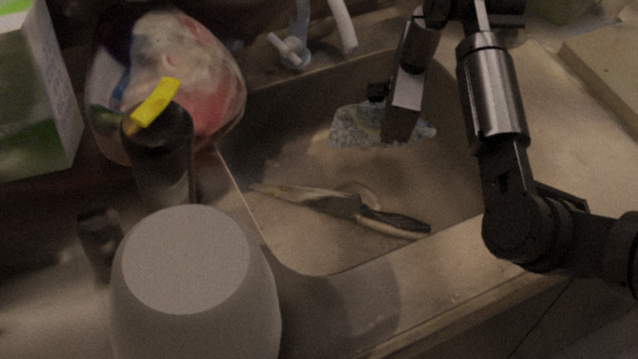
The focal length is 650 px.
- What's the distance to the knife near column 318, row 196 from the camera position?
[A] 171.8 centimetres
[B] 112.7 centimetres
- B
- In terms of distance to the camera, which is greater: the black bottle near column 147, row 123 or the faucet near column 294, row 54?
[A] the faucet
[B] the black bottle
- A
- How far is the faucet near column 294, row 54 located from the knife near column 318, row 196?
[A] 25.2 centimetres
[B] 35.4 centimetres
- A
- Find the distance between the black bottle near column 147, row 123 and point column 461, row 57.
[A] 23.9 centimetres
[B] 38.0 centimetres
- B
